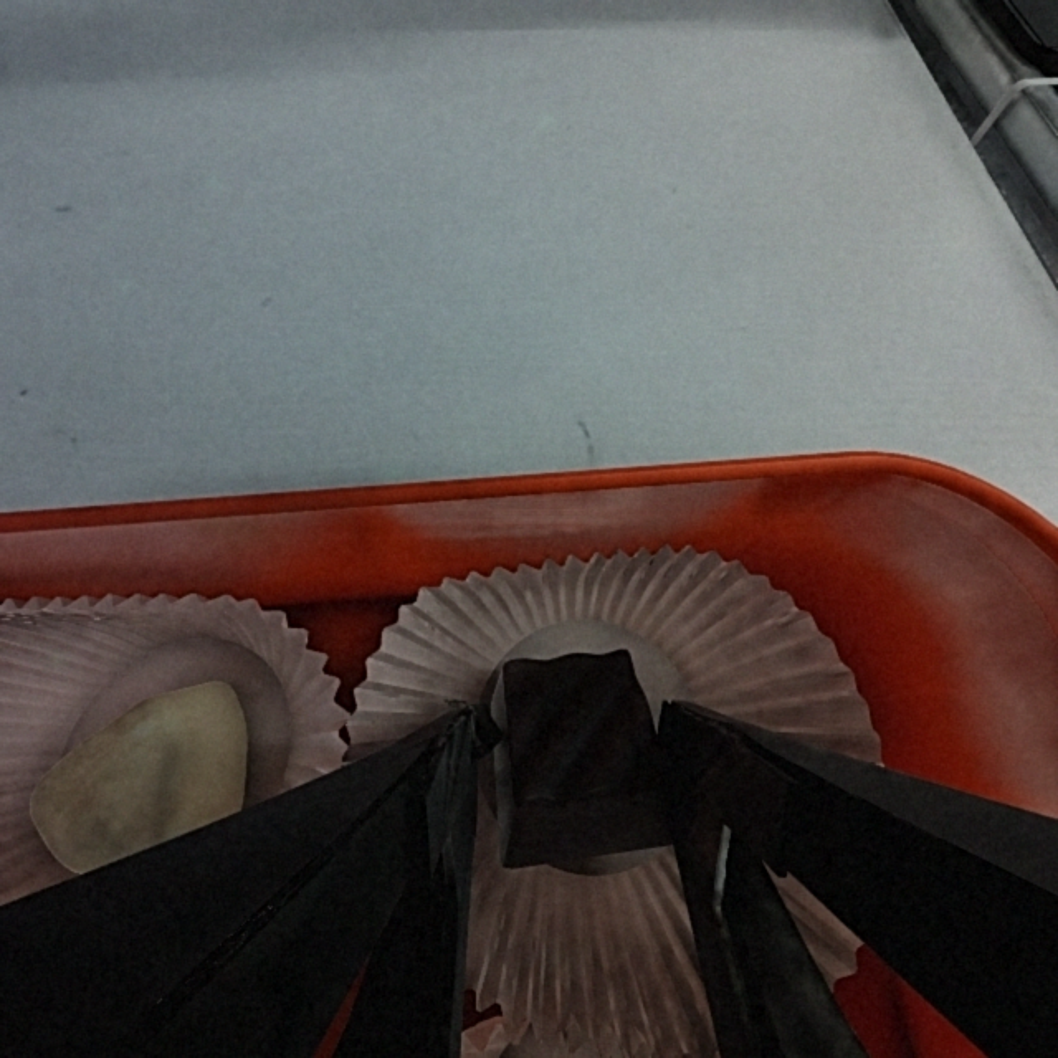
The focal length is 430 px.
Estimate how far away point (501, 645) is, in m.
0.092
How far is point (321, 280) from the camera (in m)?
0.140
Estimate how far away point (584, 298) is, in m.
0.135
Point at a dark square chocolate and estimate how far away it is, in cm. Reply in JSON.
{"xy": [582, 772], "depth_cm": 5.8}
